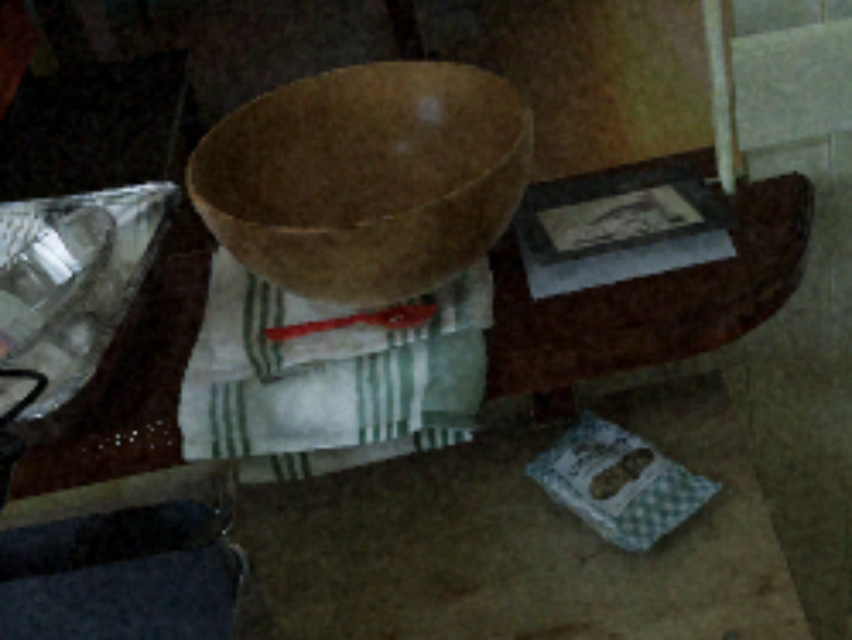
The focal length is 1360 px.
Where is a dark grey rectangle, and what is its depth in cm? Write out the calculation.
Location: (552, 241)
Edges: (520, 246), (718, 203)
Size in pixels = √((718 − 520)² + (246 − 203)²) = 203 px
Physical size ≈ 17.2 cm
Depth = focal length × physical size / size in pixels = 1360 × 17.2 / 203 = 115.2 cm
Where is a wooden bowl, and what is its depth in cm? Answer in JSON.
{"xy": [371, 159], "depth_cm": 123.3}
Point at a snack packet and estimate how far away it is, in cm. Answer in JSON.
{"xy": [603, 453], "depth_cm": 112.5}
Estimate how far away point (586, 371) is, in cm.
107.8
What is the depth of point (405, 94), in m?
1.220
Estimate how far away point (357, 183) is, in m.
1.228
